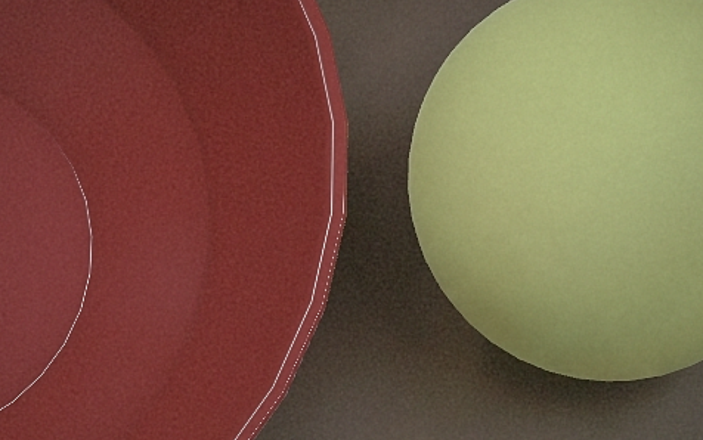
Measured from the camera, the surface at (564, 90) is 58.3 cm away.
The camera is separated from the yellow-green ball at (660, 98) by 58.2 cm.
The real-world distance between the yellow-green ball at (660, 98) and the surface at (201, 145) is approximately 8.9 cm.
From the lens, the surface at (237, 111) is about 62.5 cm away.
From the viewpoint of this photo, the surface at (201, 145) is 63.3 cm away.
From the lens, the surface at (19, 288) is about 64.0 cm away.
